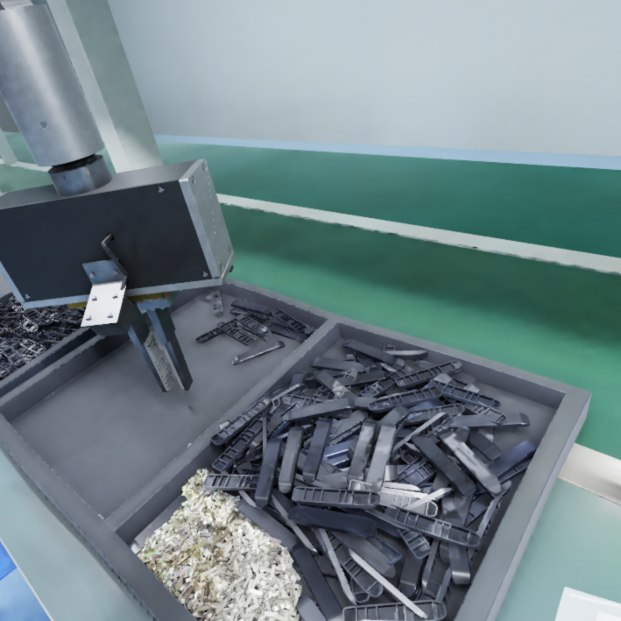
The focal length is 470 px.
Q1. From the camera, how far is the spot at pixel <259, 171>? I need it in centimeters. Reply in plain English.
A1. Somewhere near 111.7 cm.

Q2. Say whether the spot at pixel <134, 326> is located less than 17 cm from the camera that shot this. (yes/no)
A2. No.

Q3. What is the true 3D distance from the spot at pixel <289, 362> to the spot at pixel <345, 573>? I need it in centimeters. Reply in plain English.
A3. Best guess: 20.5 cm.

